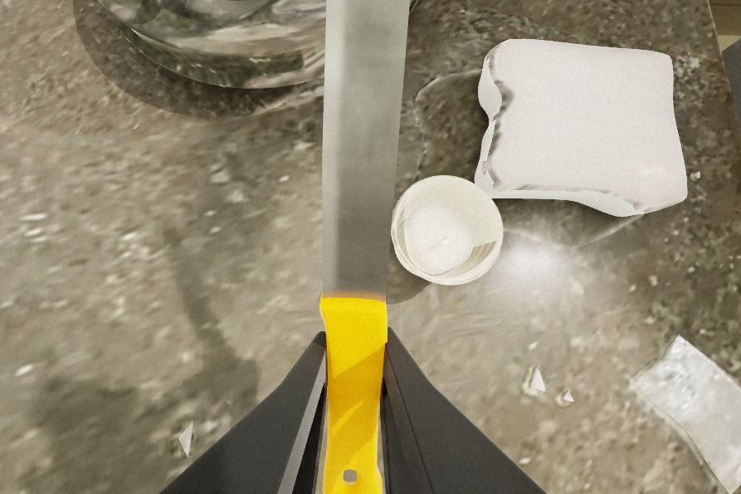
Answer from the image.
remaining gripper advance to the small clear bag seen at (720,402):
3 inches
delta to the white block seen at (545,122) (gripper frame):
5 inches to the right, 2 inches up, 6 inches forward
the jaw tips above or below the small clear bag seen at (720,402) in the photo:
Above
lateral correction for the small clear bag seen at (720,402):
Right
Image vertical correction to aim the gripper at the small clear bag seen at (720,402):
Down
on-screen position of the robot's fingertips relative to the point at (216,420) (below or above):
Above
